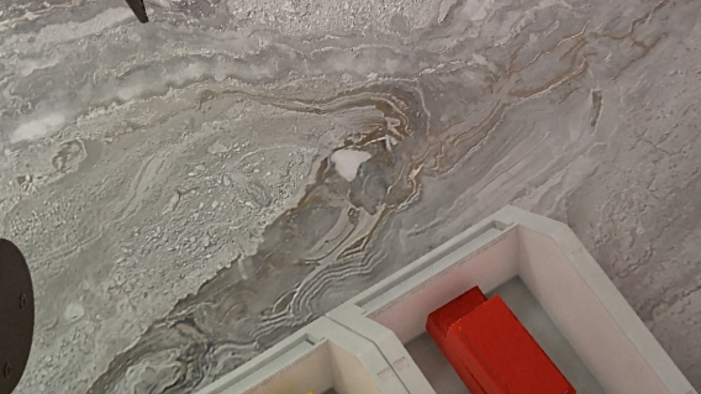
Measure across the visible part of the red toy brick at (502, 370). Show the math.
Physical span ≈ 3.7 cm
Endpoints: (482, 387), (537, 343)
Span in pixels = sqrt((537 - 482)^2 + (387 - 343)^2) = 70 px
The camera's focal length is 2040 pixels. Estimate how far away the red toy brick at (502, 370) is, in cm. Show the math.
Depth = focal length * physical span / span in pixels = 2040 * 3.7 / 70 = 107.8 cm
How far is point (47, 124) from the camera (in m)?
1.16
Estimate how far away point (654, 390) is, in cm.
101.7
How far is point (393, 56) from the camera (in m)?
1.19
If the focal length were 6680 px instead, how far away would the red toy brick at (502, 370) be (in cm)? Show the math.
Depth = focal length * physical span / span in pixels = 6680 * 3.7 / 70 = 353.1 cm
